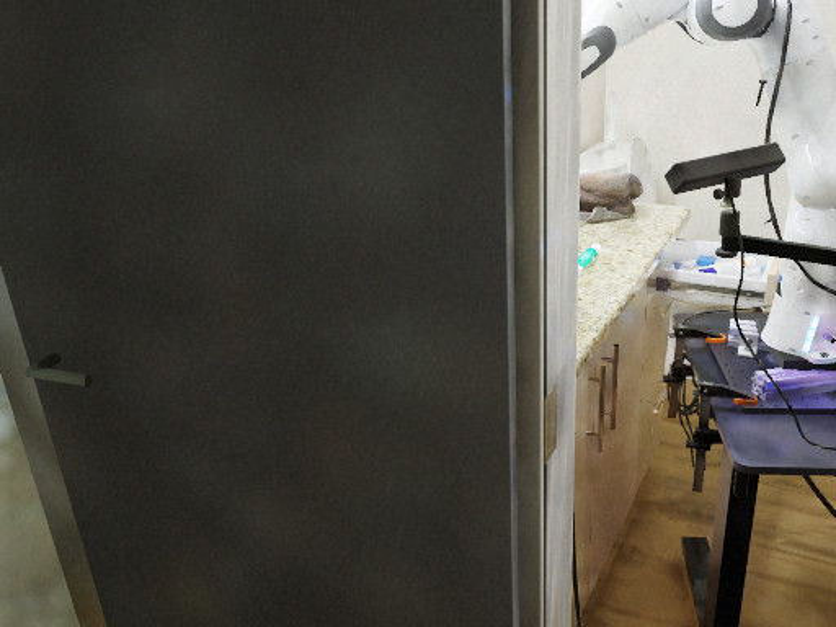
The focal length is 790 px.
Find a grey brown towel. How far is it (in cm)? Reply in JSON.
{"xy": [614, 195], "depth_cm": 205.0}
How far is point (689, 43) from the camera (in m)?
3.023
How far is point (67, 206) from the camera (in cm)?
112.8
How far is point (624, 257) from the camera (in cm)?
183.3
